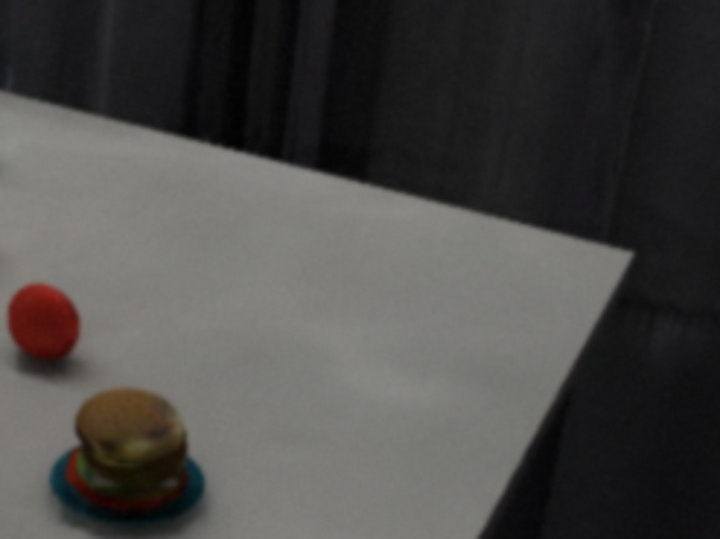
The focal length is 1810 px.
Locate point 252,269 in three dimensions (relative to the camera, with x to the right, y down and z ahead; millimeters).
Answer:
(-88, 0, 1470)

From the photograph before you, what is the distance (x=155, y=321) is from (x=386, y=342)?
0.18 meters

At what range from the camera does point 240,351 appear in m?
1.35

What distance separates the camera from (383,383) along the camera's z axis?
4.366 ft

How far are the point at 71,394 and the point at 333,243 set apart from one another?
1.139ft

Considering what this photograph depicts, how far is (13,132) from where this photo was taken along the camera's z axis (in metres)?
1.66

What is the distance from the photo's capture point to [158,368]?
1.31m

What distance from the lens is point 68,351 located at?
128.3 cm

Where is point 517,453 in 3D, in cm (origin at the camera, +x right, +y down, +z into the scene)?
(11.0, 12.9, 126.7)

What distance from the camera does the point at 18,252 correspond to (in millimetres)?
1445

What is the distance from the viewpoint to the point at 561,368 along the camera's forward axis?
1386 millimetres

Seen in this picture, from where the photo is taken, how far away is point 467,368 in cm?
136.7

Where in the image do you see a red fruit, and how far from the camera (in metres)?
(53,316), 1.266 metres

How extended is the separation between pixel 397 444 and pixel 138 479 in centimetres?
21.8

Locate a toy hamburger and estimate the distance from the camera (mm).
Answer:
(141, 438), 1106 mm

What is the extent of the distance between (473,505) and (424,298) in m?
0.30
